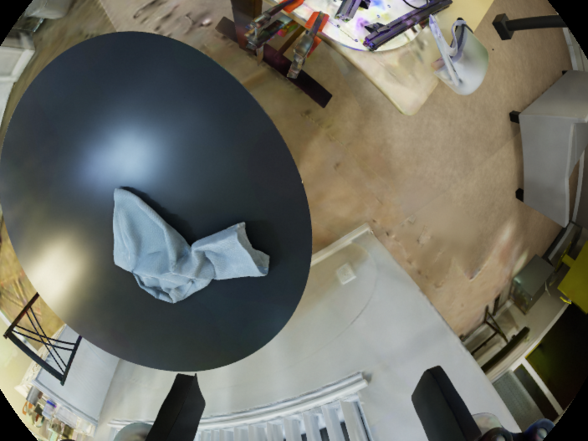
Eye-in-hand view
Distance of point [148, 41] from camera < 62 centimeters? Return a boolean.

True

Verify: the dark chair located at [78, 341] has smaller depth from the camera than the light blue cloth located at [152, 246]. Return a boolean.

False

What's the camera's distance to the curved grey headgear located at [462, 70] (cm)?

29.6

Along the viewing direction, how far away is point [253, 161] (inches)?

16.6

